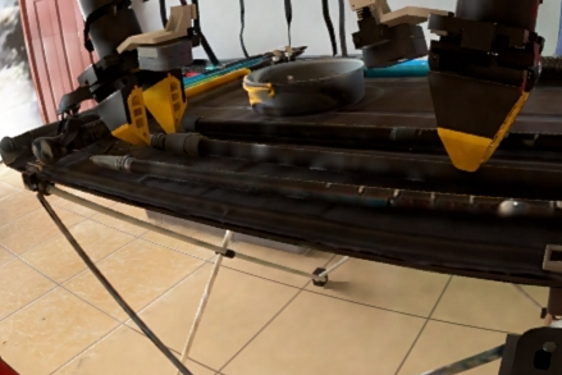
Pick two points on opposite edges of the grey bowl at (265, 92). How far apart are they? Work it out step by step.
Physical size ≈ 13.9 cm
Edges: (249, 95), (363, 79)
Size in the image = sqrt((363 - 249)^2 + (95 - 79)^2) = 115 px
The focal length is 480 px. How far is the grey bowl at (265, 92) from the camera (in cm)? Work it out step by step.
Depth = focal length * physical size / size in the image = 480 * 13.9 / 115 = 58.0 cm
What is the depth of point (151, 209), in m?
0.372
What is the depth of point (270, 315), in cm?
95.7
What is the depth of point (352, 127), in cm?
44.7
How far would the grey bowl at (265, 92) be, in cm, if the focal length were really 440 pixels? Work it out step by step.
Depth = focal length * physical size / size in the image = 440 * 13.9 / 115 = 53.2 cm
